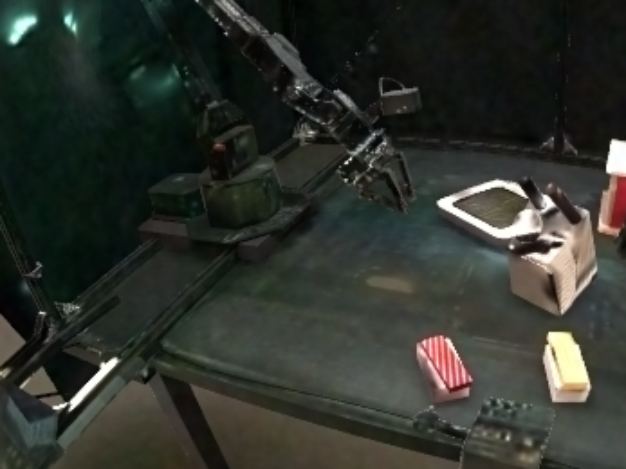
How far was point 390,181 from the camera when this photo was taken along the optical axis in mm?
635

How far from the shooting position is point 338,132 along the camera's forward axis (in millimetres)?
670

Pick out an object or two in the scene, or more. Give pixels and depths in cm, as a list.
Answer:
- holder (540, 275): 51.3 cm
- striped block (444, 356): 47.0 cm

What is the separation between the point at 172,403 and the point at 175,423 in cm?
6.6

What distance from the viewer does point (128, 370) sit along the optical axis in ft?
1.78

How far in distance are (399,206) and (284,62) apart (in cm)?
25.0

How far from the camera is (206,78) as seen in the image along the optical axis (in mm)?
741

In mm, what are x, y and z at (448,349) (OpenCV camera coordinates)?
(136, 114, 478)

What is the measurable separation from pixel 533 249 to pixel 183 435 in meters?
0.69

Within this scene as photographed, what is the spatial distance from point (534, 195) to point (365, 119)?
246 millimetres

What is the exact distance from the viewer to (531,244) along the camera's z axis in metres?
0.52

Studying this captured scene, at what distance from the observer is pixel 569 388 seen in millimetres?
410

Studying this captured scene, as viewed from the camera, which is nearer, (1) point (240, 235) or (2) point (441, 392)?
(2) point (441, 392)

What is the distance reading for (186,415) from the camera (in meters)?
0.83

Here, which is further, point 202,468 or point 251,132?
point 202,468

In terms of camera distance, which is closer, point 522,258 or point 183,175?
point 522,258

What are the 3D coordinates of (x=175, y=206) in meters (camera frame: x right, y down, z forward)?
(-0.236, -0.051, 0.840)

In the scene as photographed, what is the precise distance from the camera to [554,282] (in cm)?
50.8
